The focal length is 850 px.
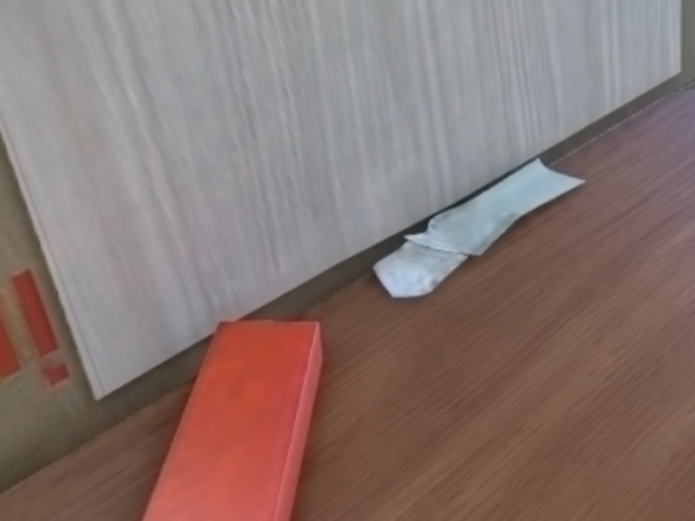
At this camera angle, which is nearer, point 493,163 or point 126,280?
point 126,280

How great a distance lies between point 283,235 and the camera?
253mm

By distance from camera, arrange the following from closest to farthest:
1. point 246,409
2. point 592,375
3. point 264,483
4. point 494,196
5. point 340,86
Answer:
point 264,483
point 246,409
point 592,375
point 340,86
point 494,196

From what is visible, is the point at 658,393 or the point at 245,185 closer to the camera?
the point at 658,393

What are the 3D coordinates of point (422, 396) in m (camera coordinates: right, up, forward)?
(0.019, -0.035, 0.221)

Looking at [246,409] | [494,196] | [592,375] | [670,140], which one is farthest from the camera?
[670,140]

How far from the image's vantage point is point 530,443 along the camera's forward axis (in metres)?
0.204

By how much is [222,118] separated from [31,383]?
3.40 inches

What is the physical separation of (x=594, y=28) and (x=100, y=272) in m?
0.224

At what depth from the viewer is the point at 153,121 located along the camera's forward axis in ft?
0.708

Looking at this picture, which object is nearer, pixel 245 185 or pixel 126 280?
pixel 126 280

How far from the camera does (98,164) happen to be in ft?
0.680

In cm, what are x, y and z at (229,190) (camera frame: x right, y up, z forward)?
(-3.3, 1.9, 23.6)

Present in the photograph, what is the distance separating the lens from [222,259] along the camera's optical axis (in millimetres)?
239

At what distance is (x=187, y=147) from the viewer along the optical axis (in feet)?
0.736

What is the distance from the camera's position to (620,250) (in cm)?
27.7

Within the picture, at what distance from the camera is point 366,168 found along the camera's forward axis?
0.272 meters

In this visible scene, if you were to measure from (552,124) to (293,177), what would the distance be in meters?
0.129

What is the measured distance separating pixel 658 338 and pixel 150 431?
138 mm

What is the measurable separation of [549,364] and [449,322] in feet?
0.106

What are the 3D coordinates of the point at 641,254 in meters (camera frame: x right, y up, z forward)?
(0.091, 0.001, 0.273)

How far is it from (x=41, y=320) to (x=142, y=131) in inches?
2.13

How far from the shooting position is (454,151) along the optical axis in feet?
0.983
